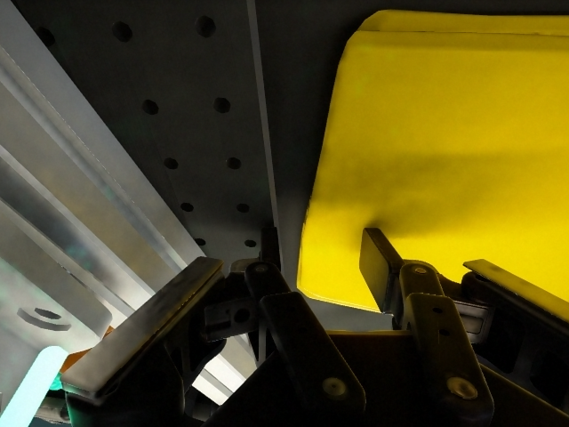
(1) I'm wondering how far the surface at (109, 222) is from the surface at (442, 259). Give it in m. A rough figure will do. Digits only.
Solution: 0.15
(2) If I'm looking through this camera, how far away is the surface at (347, 117), in m? A rough figure will do. Digits only.
Solution: 0.13
(3) Straight-line distance, the surface at (282, 28) to the surface at (198, 77), in m? A rough figure will do. Digits only.
Solution: 0.03
(4) Depth of the surface at (109, 222) from the viewer, in m? A rough figure will do. Digits only.
Solution: 0.13
(5) Let me know the depth of the surface at (419, 89). Give it in m. A rough figure will do. Digits only.
Solution: 0.12
(6) Not the pixel distance, the real one: how far is the surface at (347, 117) from the surface at (424, 11), in m? A rough figure will do. Digits only.
Solution: 0.04
